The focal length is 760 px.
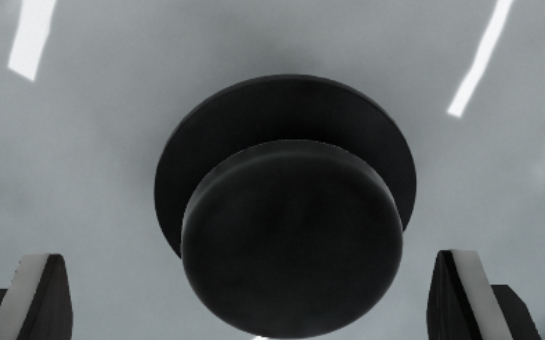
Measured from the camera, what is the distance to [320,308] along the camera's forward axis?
154 millimetres

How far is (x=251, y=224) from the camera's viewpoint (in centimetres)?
14.3

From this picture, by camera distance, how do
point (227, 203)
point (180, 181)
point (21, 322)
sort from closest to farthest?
point (21, 322), point (227, 203), point (180, 181)

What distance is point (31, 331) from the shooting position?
0.121 metres

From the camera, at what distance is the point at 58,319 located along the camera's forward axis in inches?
5.41

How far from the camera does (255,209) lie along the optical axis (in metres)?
0.143

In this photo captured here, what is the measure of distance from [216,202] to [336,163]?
0.078 feet

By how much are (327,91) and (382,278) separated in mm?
39

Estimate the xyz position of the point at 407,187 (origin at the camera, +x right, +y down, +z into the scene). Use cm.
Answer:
(3.0, 0.4, 17.0)

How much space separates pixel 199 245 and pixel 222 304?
0.049 ft

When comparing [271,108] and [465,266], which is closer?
[465,266]

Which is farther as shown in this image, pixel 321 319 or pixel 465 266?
pixel 321 319

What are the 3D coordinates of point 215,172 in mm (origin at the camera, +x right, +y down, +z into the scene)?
(-11, 0, 149)

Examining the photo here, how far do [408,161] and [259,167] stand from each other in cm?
4.0

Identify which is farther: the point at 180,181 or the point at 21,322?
the point at 180,181

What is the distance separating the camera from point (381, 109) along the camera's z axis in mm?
161

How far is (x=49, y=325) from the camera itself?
0.131m

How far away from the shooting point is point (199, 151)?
0.160 meters

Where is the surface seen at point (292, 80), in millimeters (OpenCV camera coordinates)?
(4, -18, 156)

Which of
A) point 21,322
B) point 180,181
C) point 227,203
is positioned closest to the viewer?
point 21,322

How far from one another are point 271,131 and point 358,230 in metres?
0.028

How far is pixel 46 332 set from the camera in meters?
0.130
